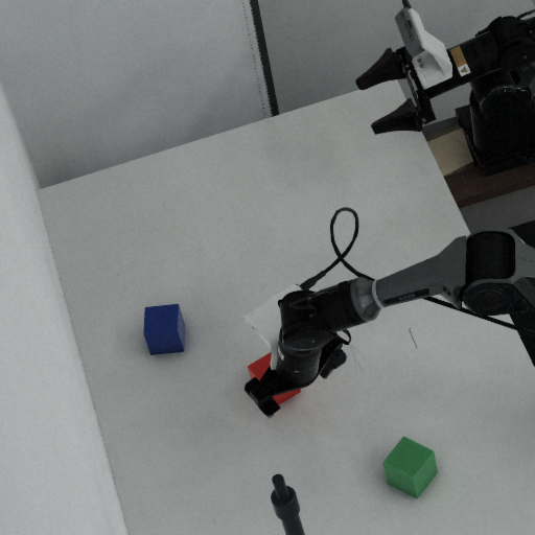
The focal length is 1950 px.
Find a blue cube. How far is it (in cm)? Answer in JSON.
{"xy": [170, 333], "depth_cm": 279.2}
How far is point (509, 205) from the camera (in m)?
2.959
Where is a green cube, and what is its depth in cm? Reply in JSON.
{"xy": [402, 462], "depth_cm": 257.3}
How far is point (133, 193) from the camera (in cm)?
304.9
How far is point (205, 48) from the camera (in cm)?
316.5
